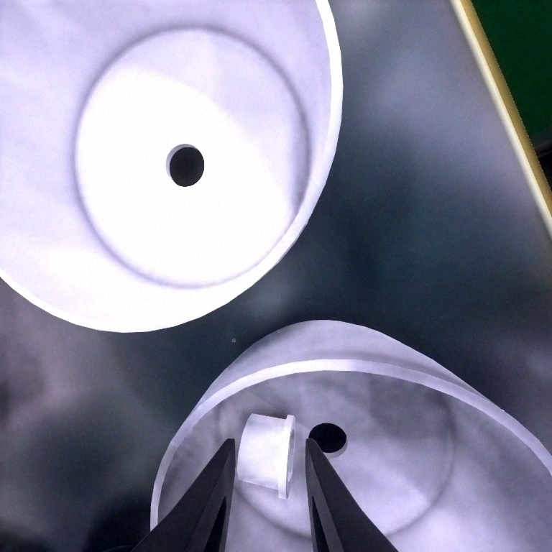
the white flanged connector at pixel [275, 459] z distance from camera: 70 mm
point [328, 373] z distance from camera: 86 mm
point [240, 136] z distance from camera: 80 mm
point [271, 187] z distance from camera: 81 mm
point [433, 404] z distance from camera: 82 mm
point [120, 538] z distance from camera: 131 mm
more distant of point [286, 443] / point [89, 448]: point [89, 448]
